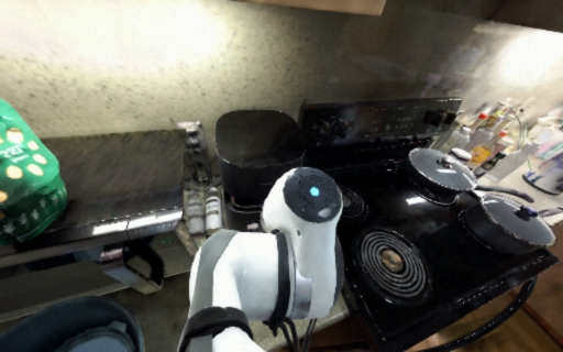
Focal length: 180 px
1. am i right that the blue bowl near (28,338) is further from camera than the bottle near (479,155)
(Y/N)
N.
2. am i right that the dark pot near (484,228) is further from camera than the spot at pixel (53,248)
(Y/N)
Y.
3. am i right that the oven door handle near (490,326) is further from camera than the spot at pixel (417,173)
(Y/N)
N.
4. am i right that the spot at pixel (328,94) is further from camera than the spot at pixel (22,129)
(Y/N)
Y.
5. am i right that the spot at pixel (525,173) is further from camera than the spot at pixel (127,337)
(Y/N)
Y.
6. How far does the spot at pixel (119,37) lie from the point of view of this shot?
Approx. 41.3 cm.
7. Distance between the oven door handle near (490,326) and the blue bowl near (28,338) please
Approx. 111.8 cm.
